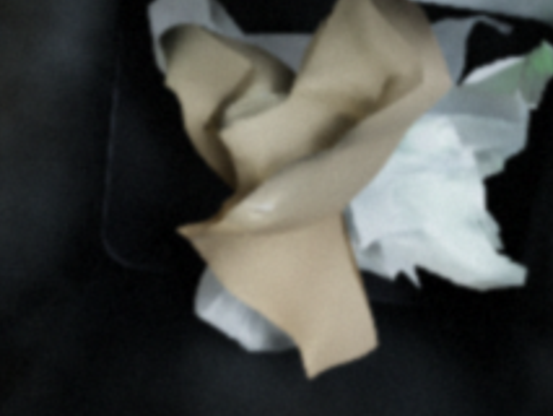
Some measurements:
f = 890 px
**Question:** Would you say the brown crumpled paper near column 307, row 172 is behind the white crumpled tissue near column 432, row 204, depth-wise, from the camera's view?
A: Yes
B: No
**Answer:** B

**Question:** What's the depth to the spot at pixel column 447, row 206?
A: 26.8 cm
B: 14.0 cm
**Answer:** A

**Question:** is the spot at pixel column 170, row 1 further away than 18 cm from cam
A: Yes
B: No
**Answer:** A

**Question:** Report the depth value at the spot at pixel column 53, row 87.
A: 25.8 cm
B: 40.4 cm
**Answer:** A

